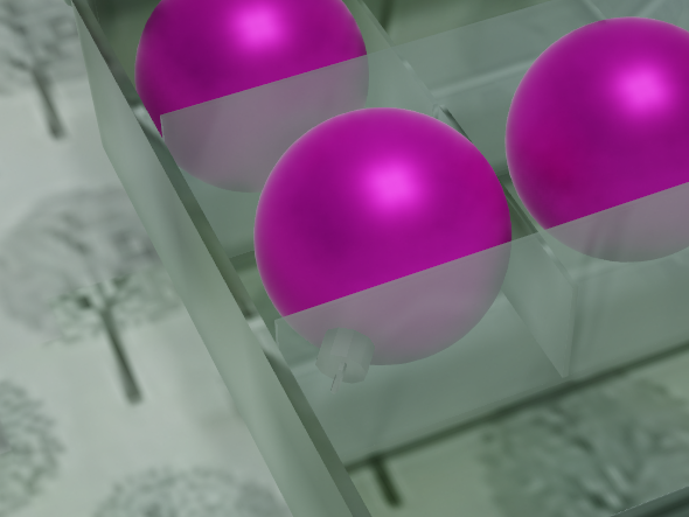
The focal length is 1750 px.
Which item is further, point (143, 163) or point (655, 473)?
point (143, 163)

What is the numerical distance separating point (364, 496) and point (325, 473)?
2.02 inches

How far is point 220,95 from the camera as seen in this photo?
1.279 feet

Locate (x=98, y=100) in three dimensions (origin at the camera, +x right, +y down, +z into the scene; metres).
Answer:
(-0.059, -0.038, 0.423)

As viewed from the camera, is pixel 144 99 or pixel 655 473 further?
pixel 144 99

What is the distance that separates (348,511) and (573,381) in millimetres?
95

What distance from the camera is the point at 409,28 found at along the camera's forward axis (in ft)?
1.54

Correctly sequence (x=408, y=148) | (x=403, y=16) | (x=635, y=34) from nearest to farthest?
(x=408, y=148) → (x=635, y=34) → (x=403, y=16)

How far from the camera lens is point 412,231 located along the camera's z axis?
351 millimetres

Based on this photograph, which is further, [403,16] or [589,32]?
[403,16]

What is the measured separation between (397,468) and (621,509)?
0.05 meters

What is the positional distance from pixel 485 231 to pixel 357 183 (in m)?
0.03

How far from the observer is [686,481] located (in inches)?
14.42

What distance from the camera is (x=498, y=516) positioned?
36.1cm

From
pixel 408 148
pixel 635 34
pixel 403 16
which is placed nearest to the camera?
pixel 408 148

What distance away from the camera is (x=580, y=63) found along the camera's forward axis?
379 mm

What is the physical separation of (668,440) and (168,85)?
13.6 centimetres

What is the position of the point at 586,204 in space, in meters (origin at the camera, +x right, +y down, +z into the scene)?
(0.052, -0.012, 0.378)

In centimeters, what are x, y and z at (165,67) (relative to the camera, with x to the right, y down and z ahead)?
(-4.1, -4.3, 39.6)

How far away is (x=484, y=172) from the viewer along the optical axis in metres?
0.37

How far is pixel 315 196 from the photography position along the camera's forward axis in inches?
14.01

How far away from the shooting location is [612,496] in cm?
36.4

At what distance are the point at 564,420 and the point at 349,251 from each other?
0.212ft
